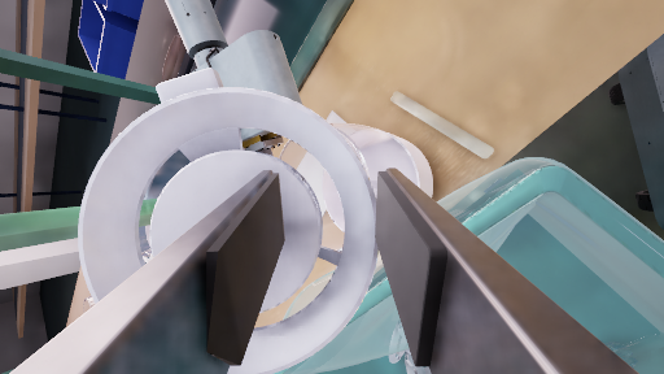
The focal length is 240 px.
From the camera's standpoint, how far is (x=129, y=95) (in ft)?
2.356

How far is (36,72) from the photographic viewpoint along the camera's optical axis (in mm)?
569

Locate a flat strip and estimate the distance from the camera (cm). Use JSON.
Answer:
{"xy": [427, 114], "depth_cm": 35.2}

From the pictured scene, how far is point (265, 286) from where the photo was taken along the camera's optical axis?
70 mm

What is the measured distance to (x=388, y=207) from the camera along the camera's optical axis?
7.2cm

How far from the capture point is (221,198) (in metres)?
0.099

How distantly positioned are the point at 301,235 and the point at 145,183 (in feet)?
0.234

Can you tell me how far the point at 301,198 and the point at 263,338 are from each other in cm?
6.5

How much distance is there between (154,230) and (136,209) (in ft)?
0.057

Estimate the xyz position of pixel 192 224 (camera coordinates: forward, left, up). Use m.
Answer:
(0.098, 0.056, -0.015)

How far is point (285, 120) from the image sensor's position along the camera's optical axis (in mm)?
103

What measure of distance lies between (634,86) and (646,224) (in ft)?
1.502

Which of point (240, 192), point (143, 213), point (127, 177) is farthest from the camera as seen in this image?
point (143, 213)

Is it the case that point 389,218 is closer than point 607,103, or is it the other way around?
point 389,218

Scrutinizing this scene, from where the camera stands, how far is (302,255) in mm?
102

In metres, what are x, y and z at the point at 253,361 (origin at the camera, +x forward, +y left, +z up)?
(0.102, 0.033, -0.073)

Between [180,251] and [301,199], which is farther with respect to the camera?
[301,199]

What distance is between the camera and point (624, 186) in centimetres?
74.4
